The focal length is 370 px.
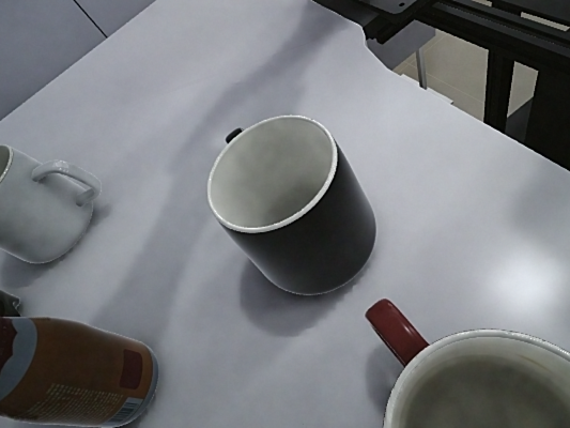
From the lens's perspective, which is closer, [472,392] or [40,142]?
[472,392]

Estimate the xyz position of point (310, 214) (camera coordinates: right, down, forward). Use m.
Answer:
(0.014, 0.000, 0.192)

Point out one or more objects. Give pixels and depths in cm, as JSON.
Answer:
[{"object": "brown drink bottle", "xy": [39, 384], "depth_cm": 20.2}, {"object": "black mug", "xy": [306, 194], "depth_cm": 30.2}, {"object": "white mug", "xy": [30, 197], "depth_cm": 35.0}]

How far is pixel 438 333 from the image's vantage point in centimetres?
22.1

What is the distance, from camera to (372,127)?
320 mm

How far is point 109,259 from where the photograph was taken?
363 mm

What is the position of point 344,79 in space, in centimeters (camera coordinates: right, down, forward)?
(5.9, -13.2, 36.5)

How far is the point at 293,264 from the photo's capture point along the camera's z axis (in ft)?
0.722

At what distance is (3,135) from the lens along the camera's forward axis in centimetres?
60.0

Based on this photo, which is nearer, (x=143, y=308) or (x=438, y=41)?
(x=143, y=308)

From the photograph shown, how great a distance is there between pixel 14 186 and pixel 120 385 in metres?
0.212

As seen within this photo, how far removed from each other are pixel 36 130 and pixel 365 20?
48.9 cm

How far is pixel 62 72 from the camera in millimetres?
664

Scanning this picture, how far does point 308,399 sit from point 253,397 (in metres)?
0.038

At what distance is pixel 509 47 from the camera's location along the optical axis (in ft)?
1.364

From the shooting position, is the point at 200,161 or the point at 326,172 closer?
the point at 326,172

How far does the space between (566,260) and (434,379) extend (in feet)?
0.345

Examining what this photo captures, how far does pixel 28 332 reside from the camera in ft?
0.677
